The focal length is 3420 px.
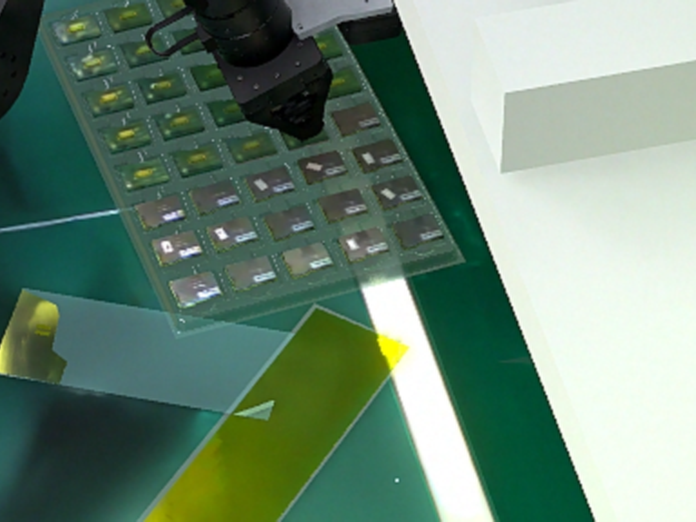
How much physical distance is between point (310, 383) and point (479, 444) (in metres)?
0.121

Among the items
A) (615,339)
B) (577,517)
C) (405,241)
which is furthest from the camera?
(405,241)

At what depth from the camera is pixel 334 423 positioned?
2.242m

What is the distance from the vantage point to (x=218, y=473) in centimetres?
221.1

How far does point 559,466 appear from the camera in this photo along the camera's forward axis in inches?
87.56

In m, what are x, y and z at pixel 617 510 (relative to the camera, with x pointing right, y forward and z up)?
(0.066, 0.839, -0.061)

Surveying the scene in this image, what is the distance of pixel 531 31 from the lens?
91.4 centimetres

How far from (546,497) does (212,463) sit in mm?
217

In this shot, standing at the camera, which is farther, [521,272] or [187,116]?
[187,116]

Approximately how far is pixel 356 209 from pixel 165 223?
0.433ft

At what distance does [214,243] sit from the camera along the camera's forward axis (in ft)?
7.687

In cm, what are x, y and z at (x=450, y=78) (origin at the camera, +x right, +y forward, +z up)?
(2.8, 94.5, 5.0)

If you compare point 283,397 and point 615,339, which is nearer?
point 615,339

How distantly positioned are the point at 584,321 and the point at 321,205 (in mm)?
1489

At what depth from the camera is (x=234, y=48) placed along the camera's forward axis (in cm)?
230.5

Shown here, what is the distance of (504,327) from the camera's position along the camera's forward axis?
7.574ft

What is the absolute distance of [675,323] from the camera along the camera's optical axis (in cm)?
88.2
